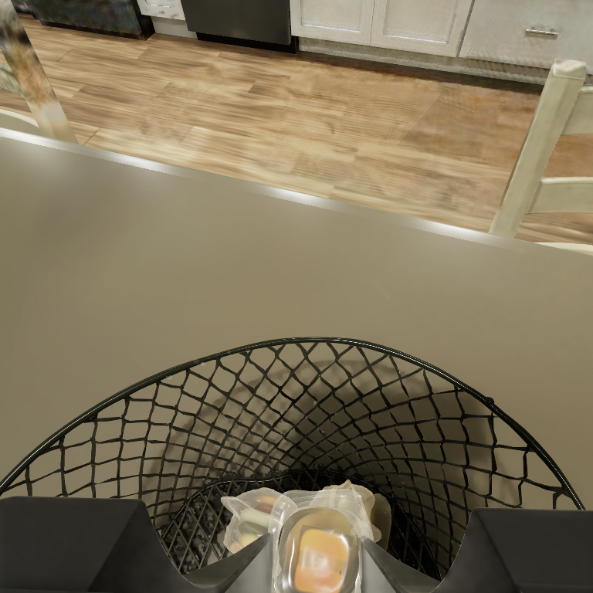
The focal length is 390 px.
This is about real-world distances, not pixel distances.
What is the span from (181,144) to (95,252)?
1699mm

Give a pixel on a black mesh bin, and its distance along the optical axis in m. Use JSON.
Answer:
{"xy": [426, 564], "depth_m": 0.197}

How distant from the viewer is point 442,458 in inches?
8.87

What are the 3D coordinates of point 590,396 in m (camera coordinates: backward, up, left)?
(-0.240, -0.061, -0.180)

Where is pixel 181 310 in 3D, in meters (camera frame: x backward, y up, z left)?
(-0.286, -0.010, 0.084)

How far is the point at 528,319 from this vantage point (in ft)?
0.883

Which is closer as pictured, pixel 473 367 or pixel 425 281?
pixel 473 367

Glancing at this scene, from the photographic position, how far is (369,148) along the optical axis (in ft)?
5.749

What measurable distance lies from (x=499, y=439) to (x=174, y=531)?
7.48 inches

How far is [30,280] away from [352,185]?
1.470 m

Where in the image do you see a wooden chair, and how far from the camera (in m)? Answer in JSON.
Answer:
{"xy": [567, 108], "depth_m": 0.356}

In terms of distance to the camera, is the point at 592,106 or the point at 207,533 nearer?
the point at 207,533

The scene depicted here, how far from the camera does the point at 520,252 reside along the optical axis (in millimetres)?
299

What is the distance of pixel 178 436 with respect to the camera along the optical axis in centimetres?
23.9

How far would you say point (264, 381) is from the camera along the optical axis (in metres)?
0.255

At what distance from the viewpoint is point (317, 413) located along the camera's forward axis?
24.2 cm

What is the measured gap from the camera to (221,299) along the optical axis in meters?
0.290

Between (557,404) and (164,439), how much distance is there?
240mm
